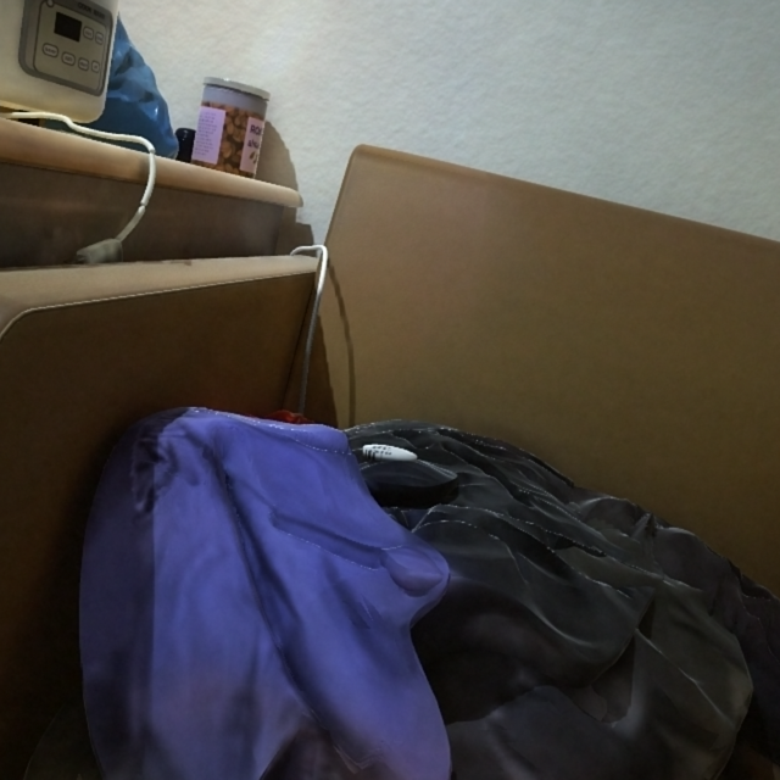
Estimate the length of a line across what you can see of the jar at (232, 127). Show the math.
True size ≈ 8.5 cm
Opposite edges: (197, 120), (262, 133)
Size in the image = √((262 - 197)² + (133 - 120)²) = 66 px
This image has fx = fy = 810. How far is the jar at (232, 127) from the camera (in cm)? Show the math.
Distance from the camera = focal length × true size / size in the image = 810 × 8.5 / 66 = 104.3 cm
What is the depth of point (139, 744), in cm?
39.5
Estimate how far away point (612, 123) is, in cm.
105.7
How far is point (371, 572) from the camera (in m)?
0.428
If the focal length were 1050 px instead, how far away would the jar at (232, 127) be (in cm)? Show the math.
Distance from the camera = focal length × true size / size in the image = 1050 × 8.5 / 66 = 135.2 cm
